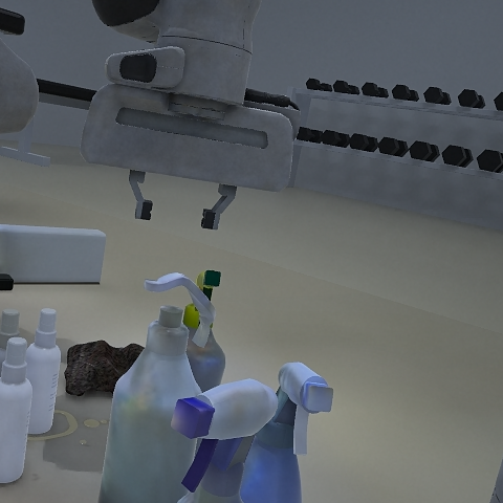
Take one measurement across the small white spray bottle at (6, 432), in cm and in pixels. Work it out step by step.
Actual span: about 9.6 cm
Opposite edges: (2, 482), (12, 383)
Span in the image = sqrt((12 - 2)^2 + (482 - 383)^2) = 100 px
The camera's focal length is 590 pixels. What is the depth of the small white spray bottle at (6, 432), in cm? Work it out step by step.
Depth = focal length * actual span / span in the image = 590 * 9.6 / 100 = 56.6 cm
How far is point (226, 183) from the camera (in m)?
0.565
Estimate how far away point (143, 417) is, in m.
0.442
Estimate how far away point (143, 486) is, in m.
0.452
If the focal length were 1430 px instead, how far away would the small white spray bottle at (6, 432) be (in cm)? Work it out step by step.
Depth = focal length * actual span / span in the image = 1430 * 9.6 / 100 = 137.3 cm
